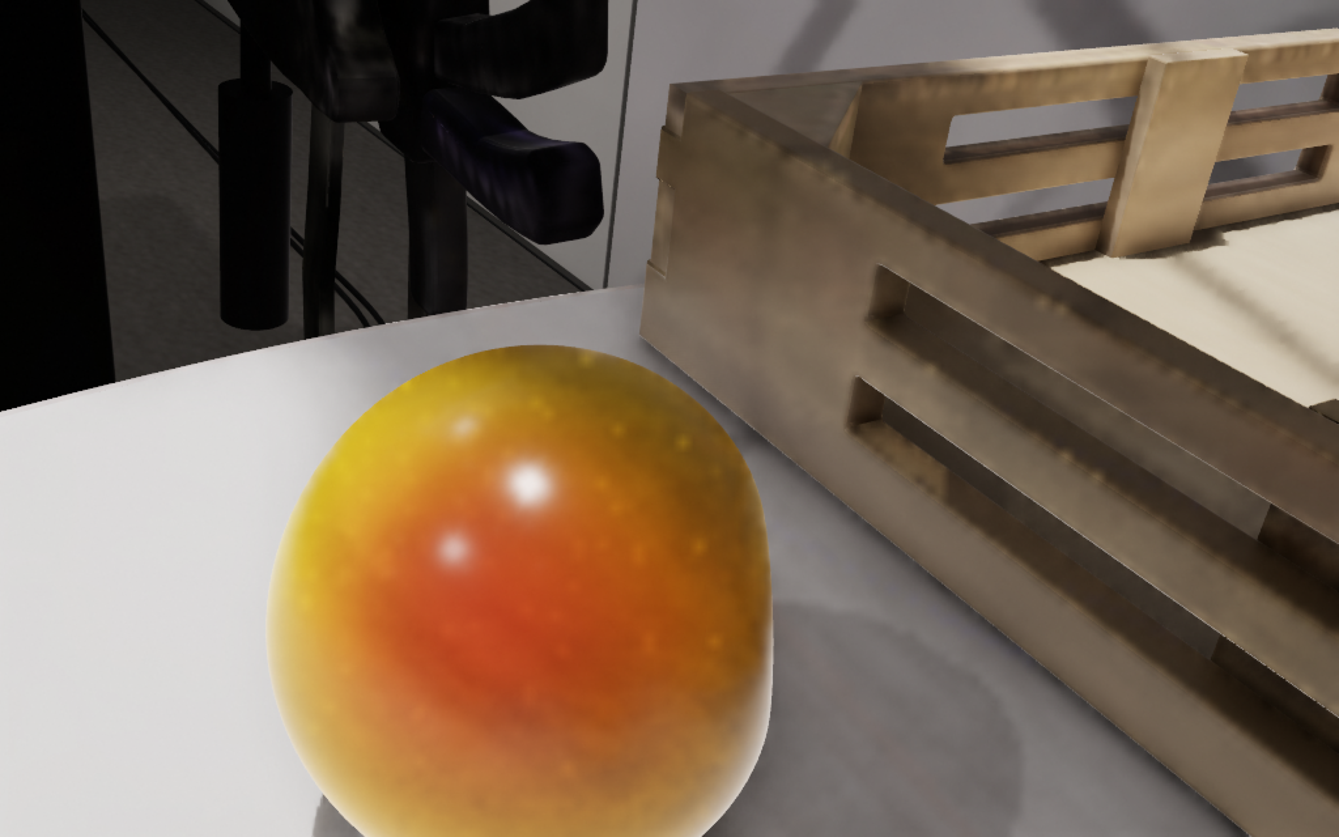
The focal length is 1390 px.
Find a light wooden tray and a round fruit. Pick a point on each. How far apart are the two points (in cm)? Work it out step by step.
Light wooden tray: at (1045, 425), depth ≈ 20.0 cm
Round fruit: at (532, 590), depth ≈ 12.5 cm
Offset across the image ≈ 6.8 cm
Depth offset = 20.0 - 12.5 = 7.5 cm
Straight-line distance = √(offset across the image² + depth offset²) = √(6.8² + 7.5²) = 10.1 cm
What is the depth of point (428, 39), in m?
0.398
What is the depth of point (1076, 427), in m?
0.201
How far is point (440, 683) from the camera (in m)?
0.125
